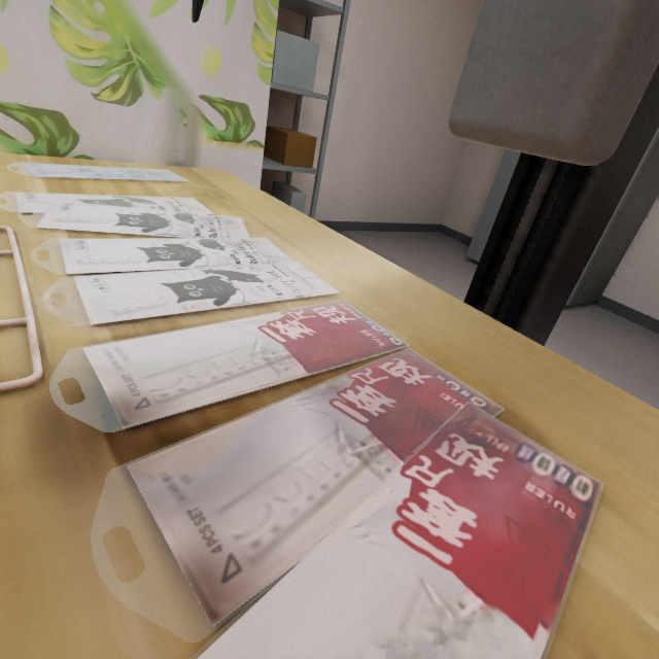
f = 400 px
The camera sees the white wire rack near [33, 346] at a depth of 9in.
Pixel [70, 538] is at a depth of 6in.
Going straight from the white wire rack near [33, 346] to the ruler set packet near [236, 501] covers 6in.
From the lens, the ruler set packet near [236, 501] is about 7in away.
